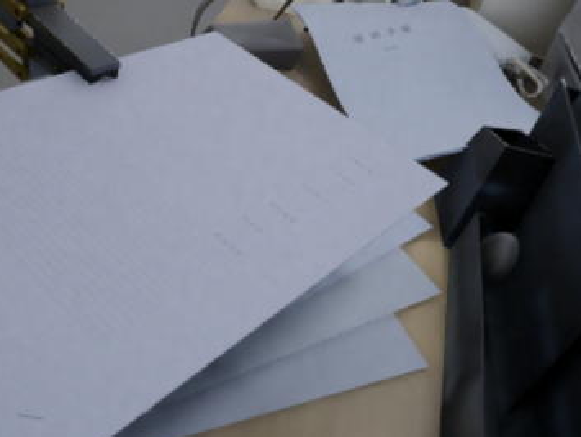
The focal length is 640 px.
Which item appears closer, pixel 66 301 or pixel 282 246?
pixel 66 301

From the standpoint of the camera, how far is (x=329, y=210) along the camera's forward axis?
349mm

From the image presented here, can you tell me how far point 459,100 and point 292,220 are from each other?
379mm

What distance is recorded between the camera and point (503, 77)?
2.288ft

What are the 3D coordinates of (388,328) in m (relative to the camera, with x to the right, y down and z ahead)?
(0.068, 0.075, 0.446)

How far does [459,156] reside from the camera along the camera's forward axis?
1.819 ft

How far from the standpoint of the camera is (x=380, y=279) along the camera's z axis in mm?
476

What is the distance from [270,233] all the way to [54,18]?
8.34 inches

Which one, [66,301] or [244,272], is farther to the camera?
[244,272]

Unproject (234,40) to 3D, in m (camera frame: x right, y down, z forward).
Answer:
(-0.058, -0.187, 0.660)

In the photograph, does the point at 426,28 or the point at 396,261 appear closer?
the point at 396,261

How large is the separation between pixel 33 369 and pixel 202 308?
72 mm

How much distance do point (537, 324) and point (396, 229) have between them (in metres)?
0.139

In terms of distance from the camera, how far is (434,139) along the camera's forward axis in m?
0.570

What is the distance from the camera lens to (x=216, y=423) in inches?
14.45

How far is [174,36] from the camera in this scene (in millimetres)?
2166

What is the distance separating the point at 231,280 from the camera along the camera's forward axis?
0.296 m
